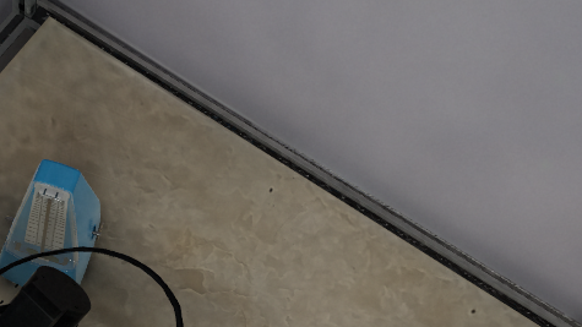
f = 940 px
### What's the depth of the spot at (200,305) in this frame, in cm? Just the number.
108.0

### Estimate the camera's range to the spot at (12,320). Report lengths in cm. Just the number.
76.7

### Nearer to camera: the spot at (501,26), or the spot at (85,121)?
spot at (501,26)

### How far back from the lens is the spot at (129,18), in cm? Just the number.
116.1

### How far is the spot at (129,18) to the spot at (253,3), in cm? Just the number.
21.6

